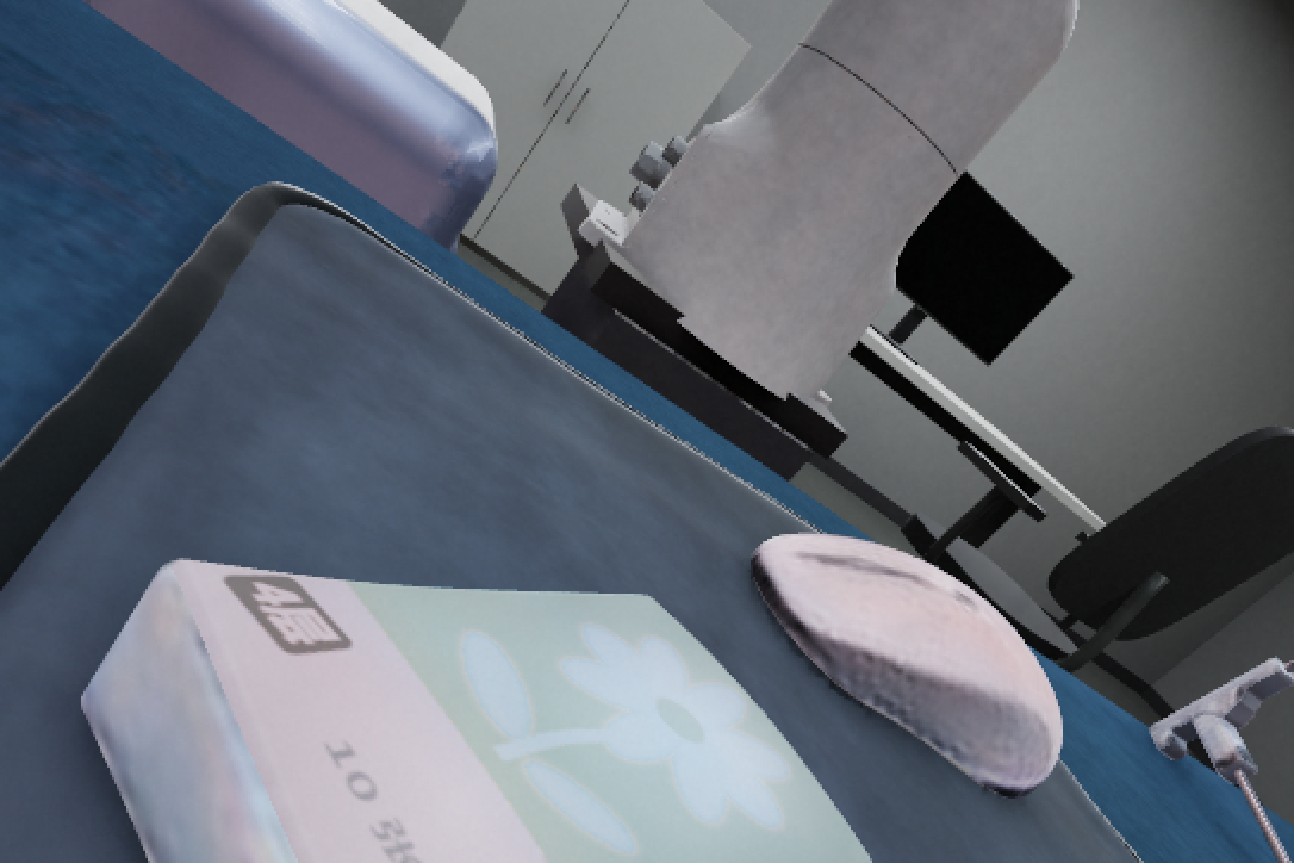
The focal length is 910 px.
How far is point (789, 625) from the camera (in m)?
0.223
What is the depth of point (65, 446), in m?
0.109
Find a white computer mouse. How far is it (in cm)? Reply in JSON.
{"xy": [954, 685], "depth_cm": 22.1}
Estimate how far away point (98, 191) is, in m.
0.186
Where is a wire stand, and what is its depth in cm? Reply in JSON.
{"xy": [1214, 706], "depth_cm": 45.8}
